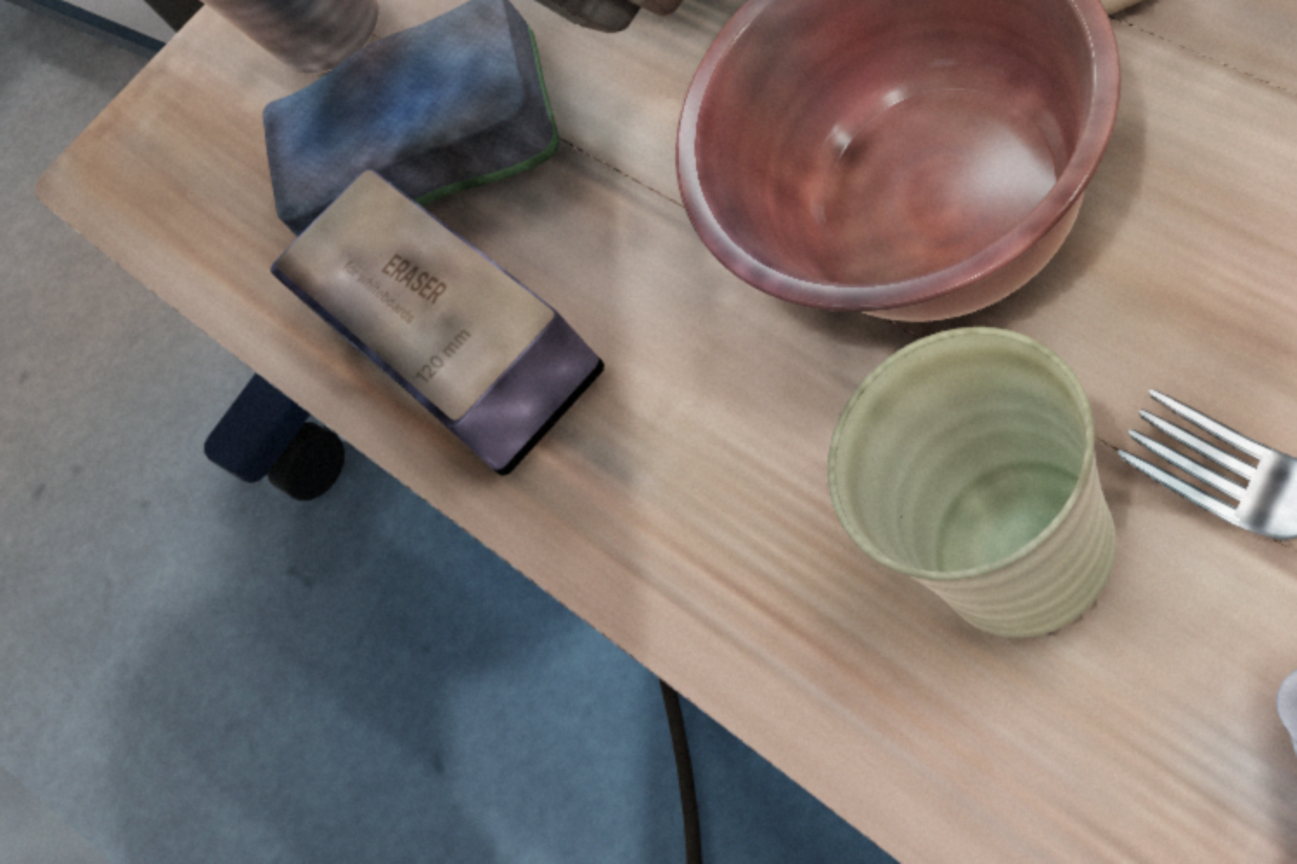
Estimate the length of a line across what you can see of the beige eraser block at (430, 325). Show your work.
Physical size ≈ 5.6 cm
Opposite edges: (388, 374), (490, 258)
Size in the image = √((490 − 388)² + (374 − 258)²) = 154 px
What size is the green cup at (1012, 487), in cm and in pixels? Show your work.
Physical size ≈ 9.9 cm
Opposite edges: (858, 386), (1114, 555)
Size in the image = √((1114 − 858)² + (555 − 386)²) = 307 px
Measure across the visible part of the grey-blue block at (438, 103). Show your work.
Physical size ≈ 11.8 cm
Opposite edges: (268, 160), (541, 69)
Size in the image = √((541 − 268)² + (160 − 69)²) = 288 px
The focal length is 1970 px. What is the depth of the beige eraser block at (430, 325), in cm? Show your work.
Distance from the camera = focal length × physical size / size in the image = 1970 × 5.6 / 154 = 71.6 cm
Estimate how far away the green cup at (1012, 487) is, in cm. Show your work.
Distance from the camera = focal length × physical size / size in the image = 1970 × 9.9 / 307 = 63.5 cm
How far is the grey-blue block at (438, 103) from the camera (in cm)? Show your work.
Distance from the camera = focal length × physical size / size in the image = 1970 × 11.8 / 288 = 80.7 cm
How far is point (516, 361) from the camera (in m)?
0.70
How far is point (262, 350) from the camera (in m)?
0.80
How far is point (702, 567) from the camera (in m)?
0.68
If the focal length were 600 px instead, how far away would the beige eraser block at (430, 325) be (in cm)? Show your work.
Distance from the camera = focal length × physical size / size in the image = 600 × 5.6 / 154 = 21.8 cm
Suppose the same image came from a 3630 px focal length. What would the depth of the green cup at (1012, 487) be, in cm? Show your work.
Distance from the camera = focal length × physical size / size in the image = 3630 × 9.9 / 307 = 117.1 cm
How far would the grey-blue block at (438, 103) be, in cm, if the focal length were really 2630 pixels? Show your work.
Distance from the camera = focal length × physical size / size in the image = 2630 × 11.8 / 288 = 107.8 cm
